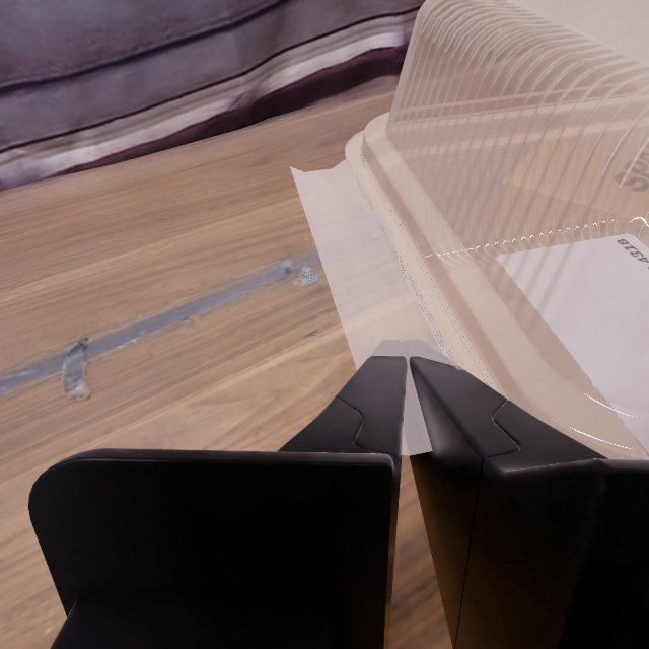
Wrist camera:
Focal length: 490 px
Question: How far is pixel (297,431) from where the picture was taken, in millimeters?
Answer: 278 millimetres

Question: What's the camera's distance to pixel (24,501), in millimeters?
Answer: 255 millimetres

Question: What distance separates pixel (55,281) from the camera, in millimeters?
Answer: 386 millimetres

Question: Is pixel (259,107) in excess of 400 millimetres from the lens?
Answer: yes

